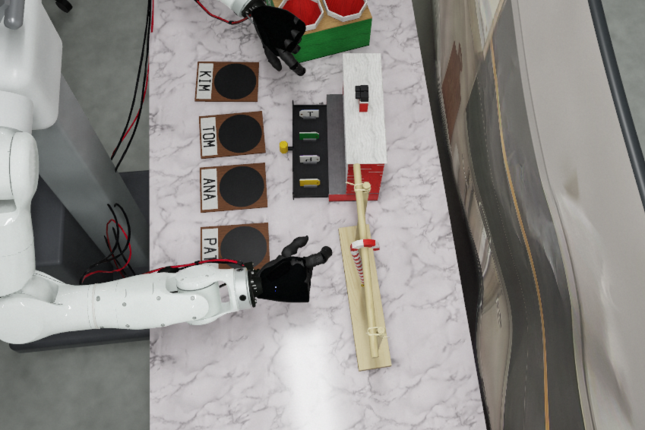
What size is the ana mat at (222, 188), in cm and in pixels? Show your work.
Actual span ≈ 15.7 cm
Edge pixels: (199, 190), (266, 185)
Apparent span = √((266 - 199)² + (190 - 185)²) = 67 px
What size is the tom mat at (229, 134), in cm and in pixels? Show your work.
Actual span ≈ 15.5 cm
Edge pixels: (199, 137), (263, 132)
Apparent span = √((263 - 199)² + (137 - 132)²) = 64 px
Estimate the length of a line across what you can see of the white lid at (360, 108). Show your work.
Actual span ≈ 8.9 cm
Edge pixels: (344, 109), (384, 107)
Apparent span = √((384 - 344)² + (109 - 107)²) = 40 px
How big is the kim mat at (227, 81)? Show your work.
Actual span ≈ 15.6 cm
Edge pixels: (196, 81), (258, 81)
Apparent span = 258 - 196 = 62 px
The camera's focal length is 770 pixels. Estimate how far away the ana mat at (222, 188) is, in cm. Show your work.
Distance from the camera = focal length · actual span / apparent span = 770 · 15.7 / 67 = 180.4 cm
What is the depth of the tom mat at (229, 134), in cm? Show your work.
Distance from the camera = focal length · actual span / apparent span = 770 · 15.5 / 64 = 186.5 cm
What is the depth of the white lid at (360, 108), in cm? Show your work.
Distance from the camera = focal length · actual span / apparent span = 770 · 8.9 / 40 = 171.3 cm
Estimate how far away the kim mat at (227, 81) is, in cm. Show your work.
Distance from the camera = focal length · actual span / apparent span = 770 · 15.6 / 62 = 193.7 cm
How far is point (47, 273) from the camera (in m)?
1.877
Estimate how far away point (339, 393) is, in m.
1.670
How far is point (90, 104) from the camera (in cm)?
273.4
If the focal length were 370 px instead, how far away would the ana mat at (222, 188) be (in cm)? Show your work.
Distance from the camera = focal length · actual span / apparent span = 370 · 15.7 / 67 = 86.7 cm
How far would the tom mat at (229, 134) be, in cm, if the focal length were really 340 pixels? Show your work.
Distance from the camera = focal length · actual span / apparent span = 340 · 15.5 / 64 = 82.3 cm
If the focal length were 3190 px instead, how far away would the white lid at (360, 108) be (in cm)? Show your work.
Distance from the camera = focal length · actual span / apparent span = 3190 · 8.9 / 40 = 709.8 cm
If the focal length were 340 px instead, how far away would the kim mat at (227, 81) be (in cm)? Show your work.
Distance from the camera = focal length · actual span / apparent span = 340 · 15.6 / 62 = 85.5 cm
